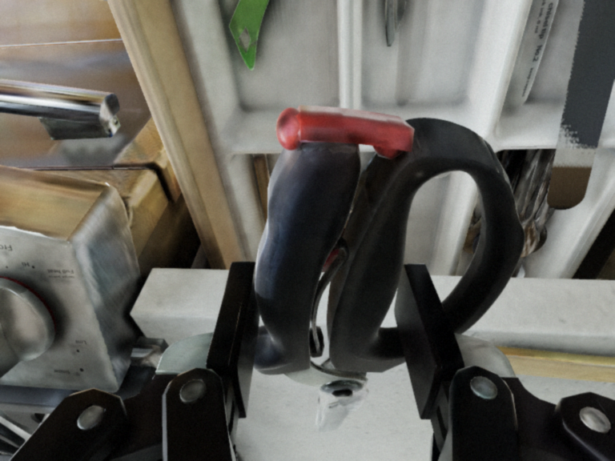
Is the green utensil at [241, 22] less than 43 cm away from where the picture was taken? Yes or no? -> yes
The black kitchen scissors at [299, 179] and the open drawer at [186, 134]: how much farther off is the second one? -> 16.9 cm
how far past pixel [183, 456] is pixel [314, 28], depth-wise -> 19.7 cm
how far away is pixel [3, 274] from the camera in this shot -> 21.7 cm
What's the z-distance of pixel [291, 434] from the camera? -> 37.5 cm
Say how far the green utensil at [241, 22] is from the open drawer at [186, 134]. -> 8.6 cm
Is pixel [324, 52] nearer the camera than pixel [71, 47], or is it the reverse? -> pixel [324, 52]
